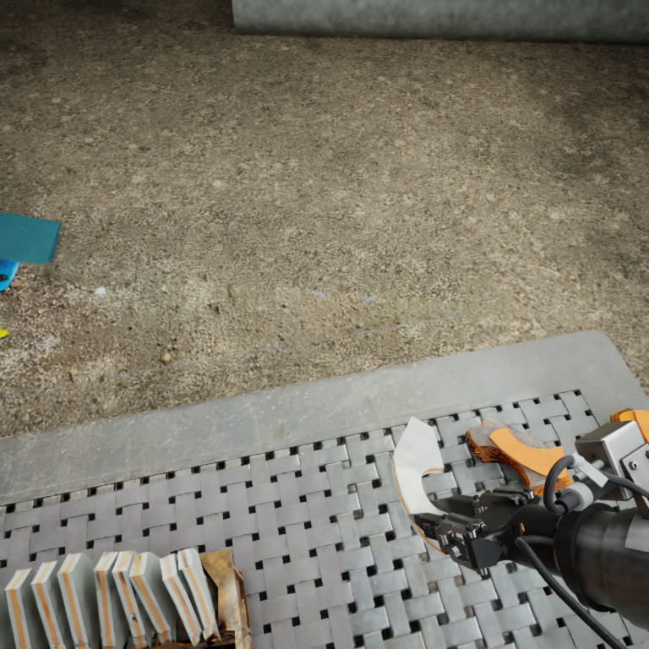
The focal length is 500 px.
Of the surface at column 32, row 373 and the stacked scale located at column 482, row 431, the one farther from the camera is the surface at column 32, row 373.
The distance between the lens and the surface at column 42, row 199 is 5.0 feet.
Measured in 3D, the distance from the surface at column 134, row 236 to the stacked scale located at column 482, row 431 is 3.8 feet.
In camera coordinates, the surface at column 134, row 236 has a depth of 4.7 feet.
From the lens, the surface at column 199, row 597 is about 1.4 feet away.
The range from the camera to the surface at column 580, row 332 is 2.7 feet.
The distance of the surface at column 537, row 140 from the surface at column 199, row 597 is about 5.9 feet.
